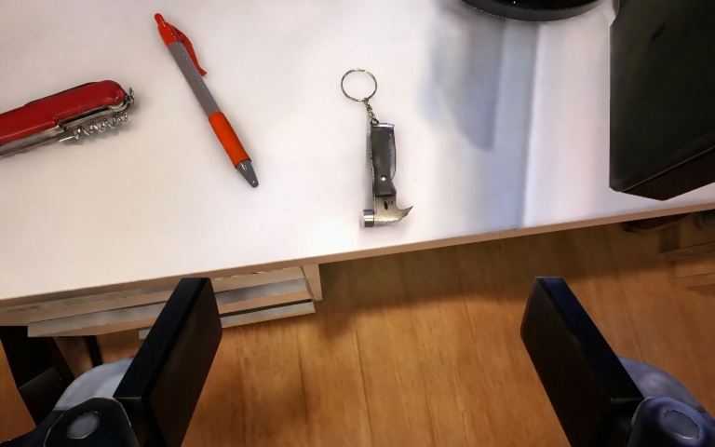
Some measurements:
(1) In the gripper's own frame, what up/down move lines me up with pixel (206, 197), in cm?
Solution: Down 4.3 centimetres.
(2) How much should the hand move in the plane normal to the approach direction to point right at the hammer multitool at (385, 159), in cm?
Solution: Right 1.4 centimetres and down 2.2 centimetres.
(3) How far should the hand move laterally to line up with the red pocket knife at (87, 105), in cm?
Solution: Left 17.1 centimetres.
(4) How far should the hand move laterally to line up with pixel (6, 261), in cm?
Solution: Left 21.2 centimetres.
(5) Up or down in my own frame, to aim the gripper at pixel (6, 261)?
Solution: Down.
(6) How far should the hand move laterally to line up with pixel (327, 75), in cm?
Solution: Left 2.5 centimetres.
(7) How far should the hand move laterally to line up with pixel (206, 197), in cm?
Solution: Left 10.1 centimetres.
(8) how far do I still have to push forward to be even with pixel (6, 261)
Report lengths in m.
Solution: 0.099 metres.
